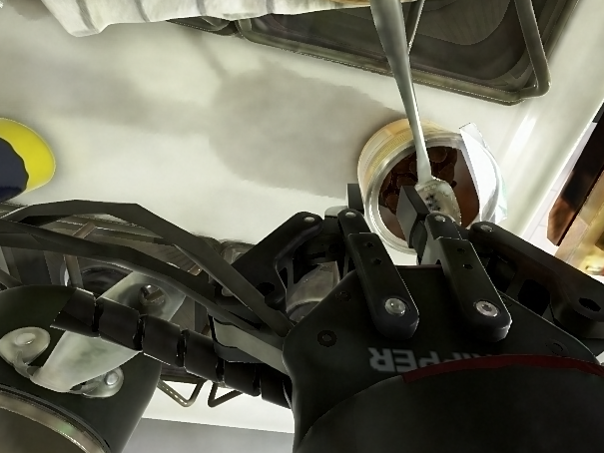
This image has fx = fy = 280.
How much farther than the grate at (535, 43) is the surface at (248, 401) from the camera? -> by 26.6 cm
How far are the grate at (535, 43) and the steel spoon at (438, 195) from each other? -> 10.4 cm or so.
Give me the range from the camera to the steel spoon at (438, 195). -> About 18.1 cm.
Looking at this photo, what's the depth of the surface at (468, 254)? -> I'd say 9.3 cm.
